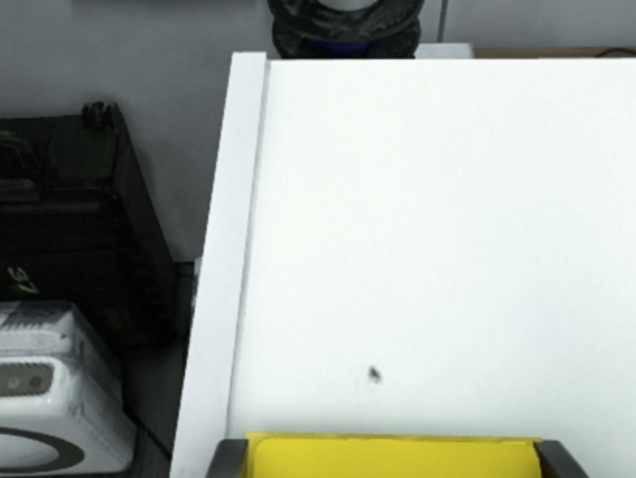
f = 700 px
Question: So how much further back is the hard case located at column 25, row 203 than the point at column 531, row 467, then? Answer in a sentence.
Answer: The distance from the camera to the hard case located at column 25, row 203 exceeds that to the point at column 531, row 467 by 113.3 cm.

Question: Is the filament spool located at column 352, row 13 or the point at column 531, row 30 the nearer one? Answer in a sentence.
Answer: Between the point at column 531, row 30 and the filament spool located at column 352, row 13, the nearer to the camera turns out to be the filament spool located at column 352, row 13.

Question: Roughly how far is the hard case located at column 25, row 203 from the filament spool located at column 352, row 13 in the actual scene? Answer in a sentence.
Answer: The hard case located at column 25, row 203 and the filament spool located at column 352, row 13 sit about 72.0 cm from each other.

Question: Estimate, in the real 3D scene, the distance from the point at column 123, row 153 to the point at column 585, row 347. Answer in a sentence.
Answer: The point at column 585, row 347 lies at a distance from the point at column 123, row 153 of about 131.9 cm.

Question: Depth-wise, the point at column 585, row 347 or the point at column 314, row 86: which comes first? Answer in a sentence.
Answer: Comparing the point at column 585, row 347 and the point at column 314, row 86, the smaller distance from the camera belongs to the point at column 585, row 347.

